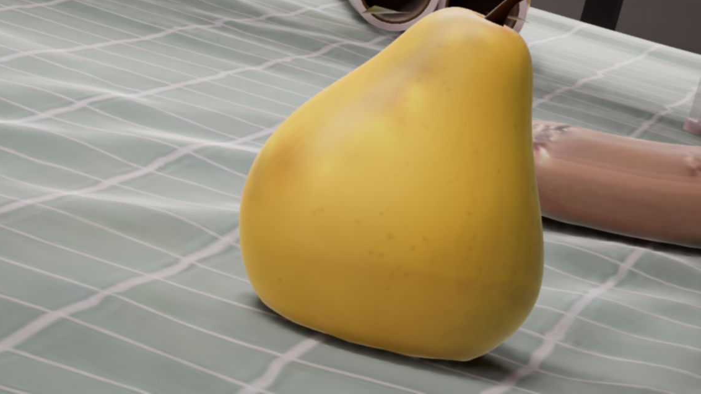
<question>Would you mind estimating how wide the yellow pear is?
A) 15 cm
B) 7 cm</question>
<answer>B)</answer>
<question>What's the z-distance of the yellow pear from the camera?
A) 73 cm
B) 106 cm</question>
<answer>A)</answer>
